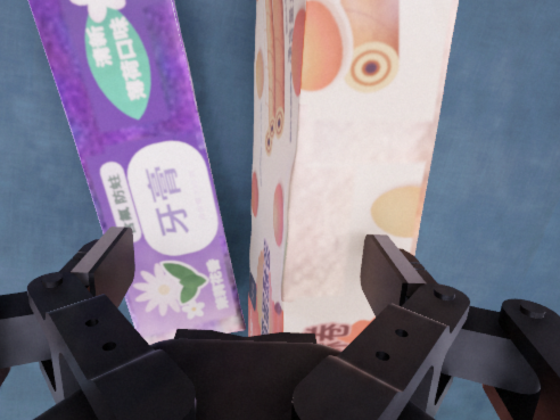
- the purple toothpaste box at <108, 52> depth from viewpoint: 0.157 metres
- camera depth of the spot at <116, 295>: 0.128 metres
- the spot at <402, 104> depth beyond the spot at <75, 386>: 0.058 metres
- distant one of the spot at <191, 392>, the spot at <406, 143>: the spot at <406, 143>
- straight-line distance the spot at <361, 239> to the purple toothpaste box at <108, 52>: 0.127 metres
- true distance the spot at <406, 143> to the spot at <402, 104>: 0.015 metres
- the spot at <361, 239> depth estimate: 0.158 metres
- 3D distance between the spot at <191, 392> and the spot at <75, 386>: 0.041 metres
